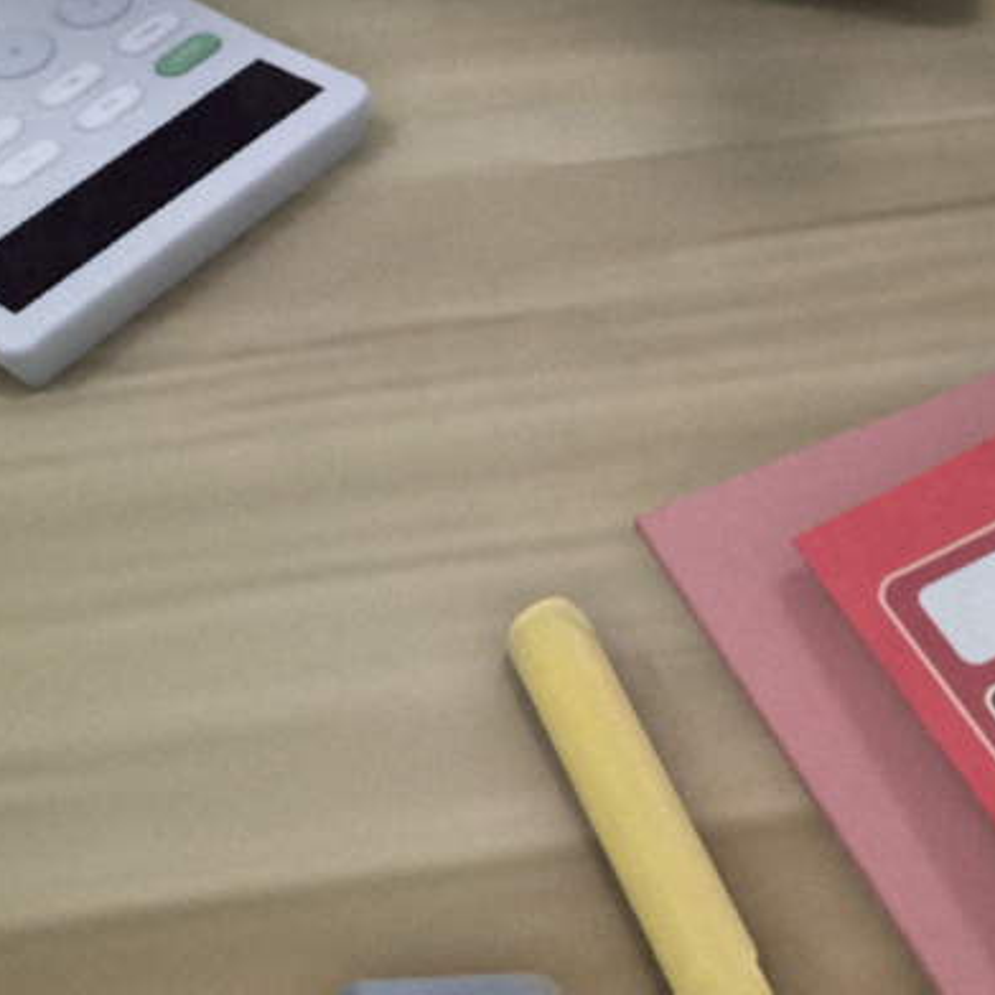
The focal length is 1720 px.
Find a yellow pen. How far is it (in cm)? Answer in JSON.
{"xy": [698, 927], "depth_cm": 22.2}
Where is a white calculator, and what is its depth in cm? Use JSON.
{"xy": [148, 141], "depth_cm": 32.0}
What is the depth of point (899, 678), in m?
0.236
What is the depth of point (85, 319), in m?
0.293
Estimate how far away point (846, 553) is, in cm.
25.4
